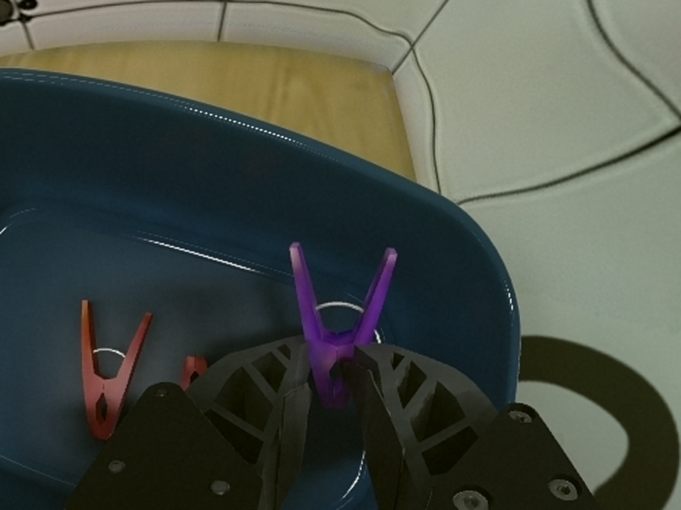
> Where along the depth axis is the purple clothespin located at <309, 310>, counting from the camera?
10.8 cm
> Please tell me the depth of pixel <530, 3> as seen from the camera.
11.9 cm
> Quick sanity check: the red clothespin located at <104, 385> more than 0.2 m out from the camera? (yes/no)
no
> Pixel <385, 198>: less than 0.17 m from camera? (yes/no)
yes
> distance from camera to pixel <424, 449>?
5.8 cm
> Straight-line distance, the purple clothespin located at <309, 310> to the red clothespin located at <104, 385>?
8.9 cm
